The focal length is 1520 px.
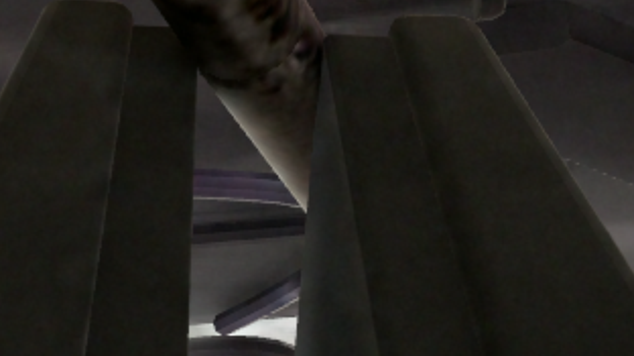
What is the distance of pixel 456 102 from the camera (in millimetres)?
61

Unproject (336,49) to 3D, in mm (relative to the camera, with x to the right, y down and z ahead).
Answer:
(1, -6, 67)

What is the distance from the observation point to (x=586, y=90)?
0.624 ft

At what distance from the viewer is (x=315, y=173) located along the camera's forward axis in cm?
7.0

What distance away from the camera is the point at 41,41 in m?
0.06

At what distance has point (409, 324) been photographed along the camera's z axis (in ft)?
0.15

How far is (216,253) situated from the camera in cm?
24.7

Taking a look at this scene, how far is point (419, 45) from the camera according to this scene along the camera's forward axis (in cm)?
6.7

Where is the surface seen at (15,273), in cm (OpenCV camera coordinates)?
(-0.9, 0.3, 4.6)

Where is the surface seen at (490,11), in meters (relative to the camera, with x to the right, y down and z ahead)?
(0.017, -0.016, 0.152)

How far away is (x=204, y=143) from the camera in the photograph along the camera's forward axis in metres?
0.21

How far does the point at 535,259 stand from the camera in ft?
0.16
